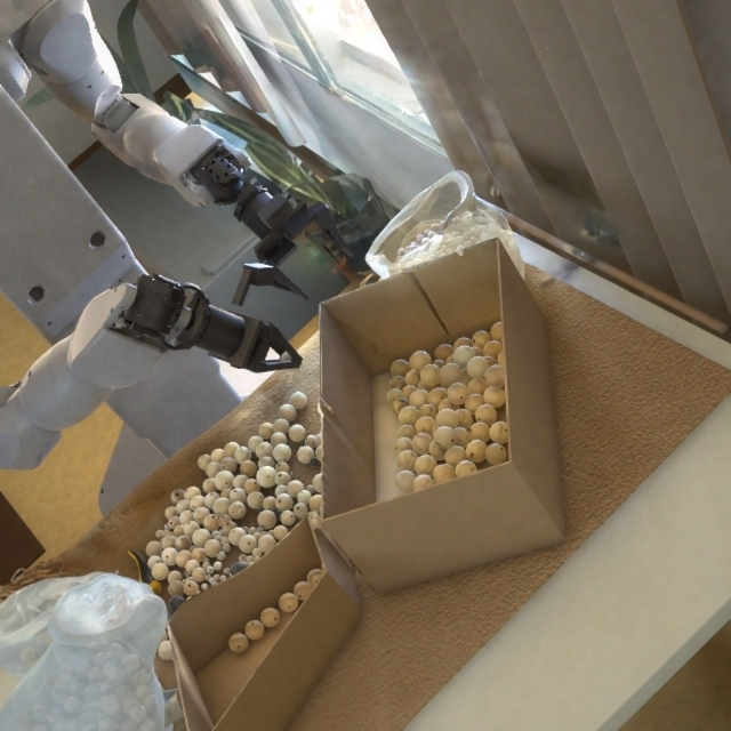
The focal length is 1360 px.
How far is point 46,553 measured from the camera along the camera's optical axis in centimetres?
326.2

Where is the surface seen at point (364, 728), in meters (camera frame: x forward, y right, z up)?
(1.617, -0.001, -0.431)

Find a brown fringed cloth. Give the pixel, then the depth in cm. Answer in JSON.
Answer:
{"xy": [600, 360], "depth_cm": 181.9}

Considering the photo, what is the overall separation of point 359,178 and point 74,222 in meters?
1.410

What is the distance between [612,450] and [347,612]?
0.390m

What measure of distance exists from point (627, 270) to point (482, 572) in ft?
1.949

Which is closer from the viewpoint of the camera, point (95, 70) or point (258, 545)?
point (258, 545)

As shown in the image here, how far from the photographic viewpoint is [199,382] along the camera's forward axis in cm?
228.5

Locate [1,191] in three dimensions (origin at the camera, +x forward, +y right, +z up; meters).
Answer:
(1.886, -0.504, 0.241)

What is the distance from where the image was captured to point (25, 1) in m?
1.894

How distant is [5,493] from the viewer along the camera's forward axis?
11.412ft

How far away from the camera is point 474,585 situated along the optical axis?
1678 millimetres

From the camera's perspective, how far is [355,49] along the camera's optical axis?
310.4cm

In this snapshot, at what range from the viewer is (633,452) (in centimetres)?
169.7

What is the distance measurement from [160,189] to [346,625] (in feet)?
6.654

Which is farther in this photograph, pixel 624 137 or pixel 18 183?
pixel 18 183

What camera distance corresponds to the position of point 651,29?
4.731 feet

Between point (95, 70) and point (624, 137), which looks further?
point (95, 70)
